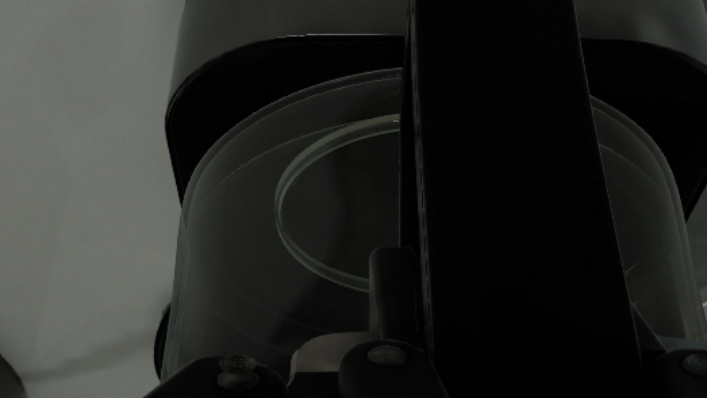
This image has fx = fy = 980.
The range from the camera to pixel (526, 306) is 0.124 m.
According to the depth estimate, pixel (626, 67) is 0.225 m from the camera.
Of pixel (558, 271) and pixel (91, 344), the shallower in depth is pixel (558, 271).
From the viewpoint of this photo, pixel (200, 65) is 0.226 m away.
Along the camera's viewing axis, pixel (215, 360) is 0.118 m out.
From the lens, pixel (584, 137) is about 0.140 m away.
